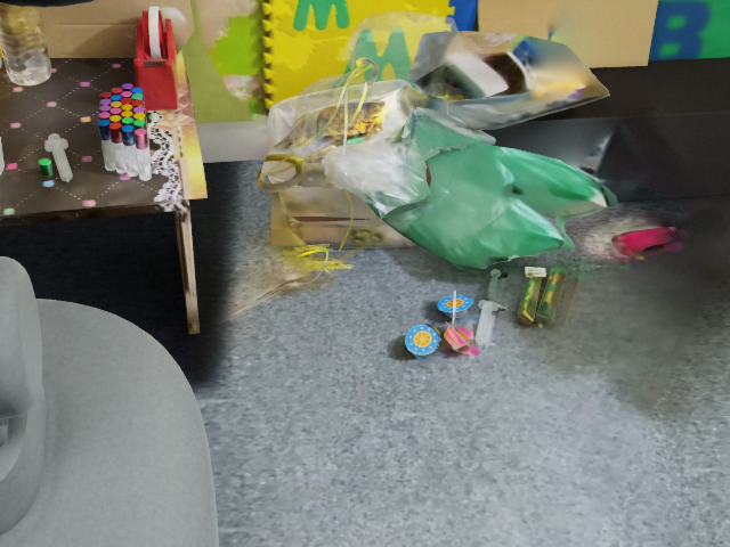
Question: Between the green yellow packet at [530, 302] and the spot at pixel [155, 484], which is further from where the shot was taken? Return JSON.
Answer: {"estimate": "green yellow packet at [530, 302]"}

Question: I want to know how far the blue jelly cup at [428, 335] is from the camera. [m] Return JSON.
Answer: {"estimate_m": 1.40}

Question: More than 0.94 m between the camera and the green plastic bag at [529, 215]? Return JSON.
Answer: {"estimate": true}

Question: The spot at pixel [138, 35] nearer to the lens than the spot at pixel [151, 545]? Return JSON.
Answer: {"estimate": false}

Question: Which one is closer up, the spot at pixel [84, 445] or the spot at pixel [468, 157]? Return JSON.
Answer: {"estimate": "spot at pixel [84, 445]"}

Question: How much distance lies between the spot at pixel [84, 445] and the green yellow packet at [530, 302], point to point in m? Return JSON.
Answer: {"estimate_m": 0.78}

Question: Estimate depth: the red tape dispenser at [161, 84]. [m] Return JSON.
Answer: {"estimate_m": 1.37}

